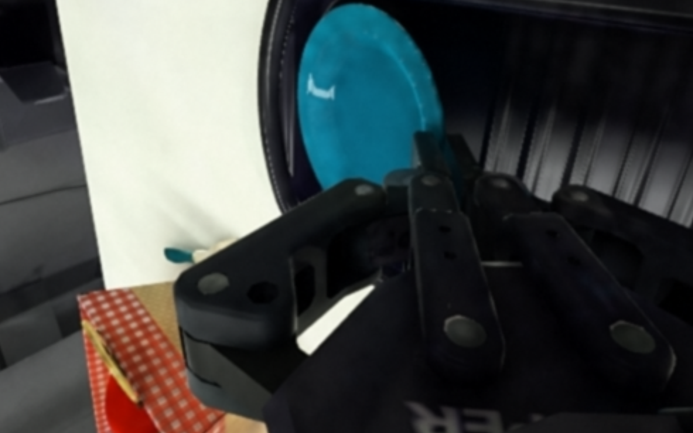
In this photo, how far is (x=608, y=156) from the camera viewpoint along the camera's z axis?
167 mm

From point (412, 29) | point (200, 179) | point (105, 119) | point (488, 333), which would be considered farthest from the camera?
point (105, 119)

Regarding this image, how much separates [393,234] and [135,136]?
1.404 ft

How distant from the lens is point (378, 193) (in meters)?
0.12

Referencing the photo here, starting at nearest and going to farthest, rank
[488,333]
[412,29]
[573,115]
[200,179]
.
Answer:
1. [488,333]
2. [573,115]
3. [412,29]
4. [200,179]

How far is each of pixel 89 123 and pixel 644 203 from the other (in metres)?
0.59

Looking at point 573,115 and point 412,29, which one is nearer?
point 573,115

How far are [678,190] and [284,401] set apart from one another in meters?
0.15

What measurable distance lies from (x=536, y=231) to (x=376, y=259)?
0.138ft

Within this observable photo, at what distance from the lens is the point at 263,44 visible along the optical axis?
0.772 feet

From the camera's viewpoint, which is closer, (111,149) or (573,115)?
(573,115)

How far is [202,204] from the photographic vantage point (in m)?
0.41

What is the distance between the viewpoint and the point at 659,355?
0.07 metres

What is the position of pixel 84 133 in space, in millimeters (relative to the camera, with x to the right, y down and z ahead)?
(-338, -109, 591)

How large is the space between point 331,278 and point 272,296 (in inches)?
1.47

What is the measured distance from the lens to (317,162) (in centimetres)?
23.6

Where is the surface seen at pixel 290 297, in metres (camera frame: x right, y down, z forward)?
(-0.010, 0.014, 0.088)

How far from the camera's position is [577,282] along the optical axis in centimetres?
8.7

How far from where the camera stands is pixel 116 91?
47.1 centimetres

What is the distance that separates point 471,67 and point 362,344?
144 millimetres

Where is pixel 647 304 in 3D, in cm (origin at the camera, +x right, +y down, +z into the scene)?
(5.6, 1.6, 9.3)

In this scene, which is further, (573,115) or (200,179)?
(200,179)

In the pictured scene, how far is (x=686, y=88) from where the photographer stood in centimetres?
14.4
